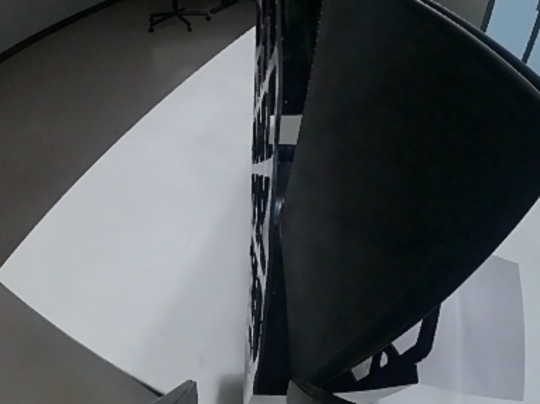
Question: Relative to my gripper, is the spot at pixel (364, 321) on the left or the right?
(A) left
(B) right
Answer: (B)

Question: From the jaws, how far left or right is the spot at pixel (503, 307)?
(A) left by 25.1 centimeters
(B) right by 25.1 centimeters
Answer: (B)

Question: How far from the tips of my gripper is the spot at pixel (218, 201)?
(A) 22.4 centimeters
(B) 10.6 centimeters
Answer: (A)

Question: how much further does the gripper need to advance to be level with the spot at pixel (364, 321)
Report lengths in cm.
Answer: 1.4 centimeters

Question: How far vertically does the spot at pixel (364, 321) sit from the gripper's forward line, in the gripper's own frame? Report lengths in cm.
Answer: up by 1.6 centimeters

